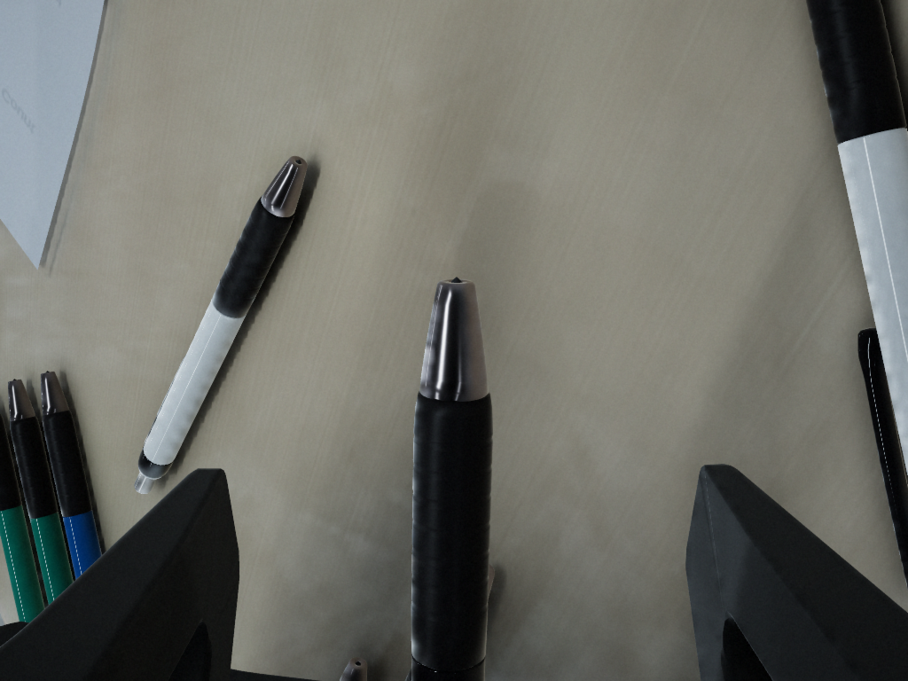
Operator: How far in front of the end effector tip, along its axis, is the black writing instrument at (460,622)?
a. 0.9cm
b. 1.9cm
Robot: b.
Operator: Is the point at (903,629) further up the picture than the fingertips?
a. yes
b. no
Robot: b.
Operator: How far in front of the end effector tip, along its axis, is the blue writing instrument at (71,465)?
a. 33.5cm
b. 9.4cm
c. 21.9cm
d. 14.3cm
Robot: c.
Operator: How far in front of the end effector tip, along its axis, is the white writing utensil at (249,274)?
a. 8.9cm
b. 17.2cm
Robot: b.
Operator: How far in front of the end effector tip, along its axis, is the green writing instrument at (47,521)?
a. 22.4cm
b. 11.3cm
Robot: a.
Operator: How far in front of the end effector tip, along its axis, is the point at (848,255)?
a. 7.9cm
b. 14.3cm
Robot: a.
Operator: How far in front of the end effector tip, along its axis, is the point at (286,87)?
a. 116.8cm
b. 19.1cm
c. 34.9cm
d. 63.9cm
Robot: b.
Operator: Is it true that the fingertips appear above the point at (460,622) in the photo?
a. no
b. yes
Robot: b.
